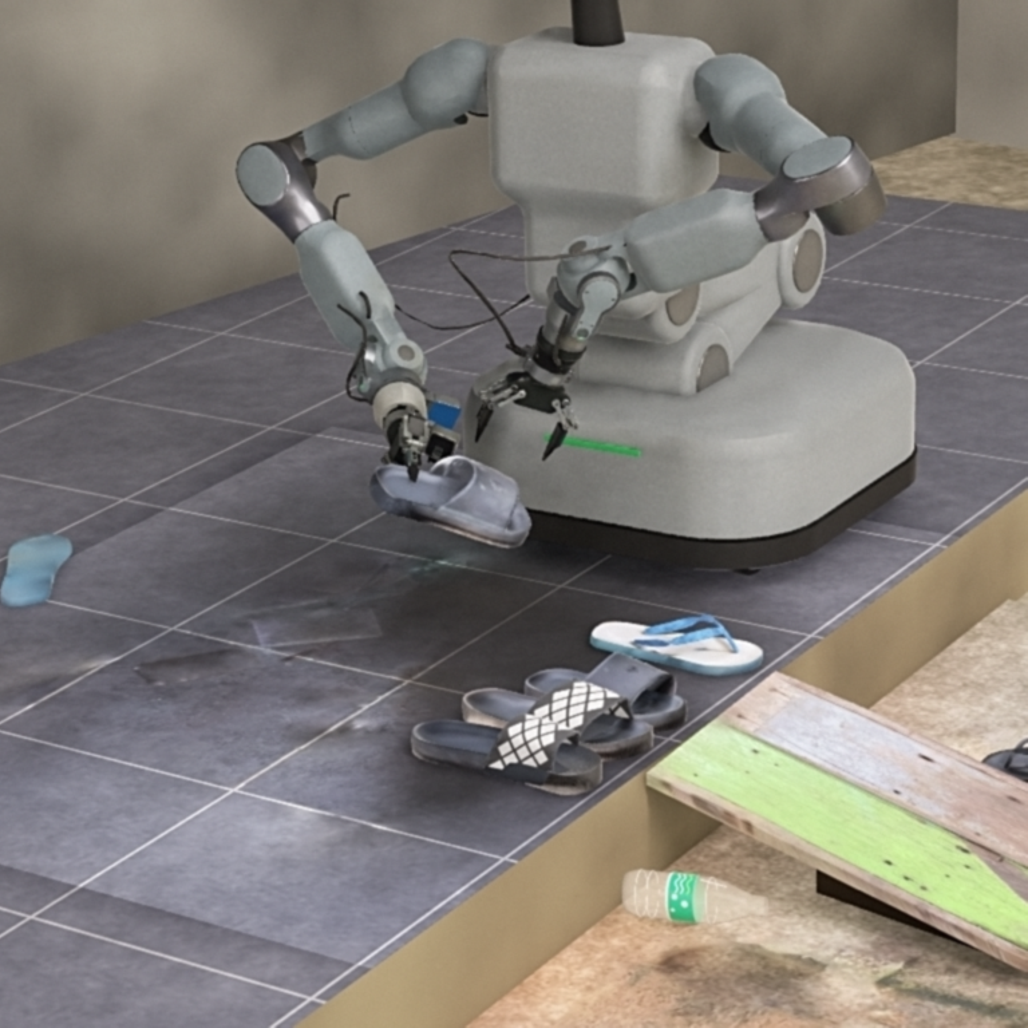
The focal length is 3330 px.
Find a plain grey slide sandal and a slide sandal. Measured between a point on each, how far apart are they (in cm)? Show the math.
Plain grey slide sandal: at (441, 501), depth ≈ 463.7 cm
Slide sandal: at (529, 739), depth ≈ 424.3 cm
Gap across the image ≈ 32.1 cm
Depth gap = 463.7 - 424.3 = 39.4 cm
Total distance = √(gap across the image² + depth gap²) = √(32.1² + 39.4²) = 50.8 cm
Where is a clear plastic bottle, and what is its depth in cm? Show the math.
Location: (672, 889)
Edge pixels: (622, 890), (768, 907)
Apparent size = √((768 - 622)² + (907 - 890)²) = 147 px
True size ≈ 18.6 cm
Depth = focal length × true size / apparent size = 3330 × 18.6 / 147 = 421.3 cm
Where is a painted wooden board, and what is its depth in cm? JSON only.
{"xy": [948, 857], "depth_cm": 423.2}
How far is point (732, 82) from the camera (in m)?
4.52
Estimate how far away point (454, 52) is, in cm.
477.4
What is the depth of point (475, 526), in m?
4.61
